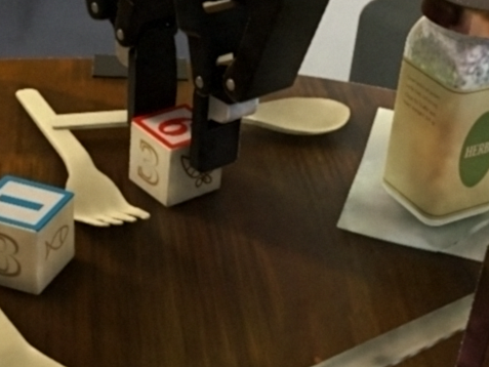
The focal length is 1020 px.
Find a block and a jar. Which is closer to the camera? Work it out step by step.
Block: pixel (40, 242), depth: about 37.0 cm
Jar: pixel (447, 128), depth: about 43.1 cm
Depths: 37.0 < 43.1
Answer: block
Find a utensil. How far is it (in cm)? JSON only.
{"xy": [330, 118], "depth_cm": 52.8}
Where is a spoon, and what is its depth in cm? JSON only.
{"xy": [2, 336], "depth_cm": 34.4}
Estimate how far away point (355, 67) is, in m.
1.625
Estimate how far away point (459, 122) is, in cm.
42.9
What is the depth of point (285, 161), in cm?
49.2
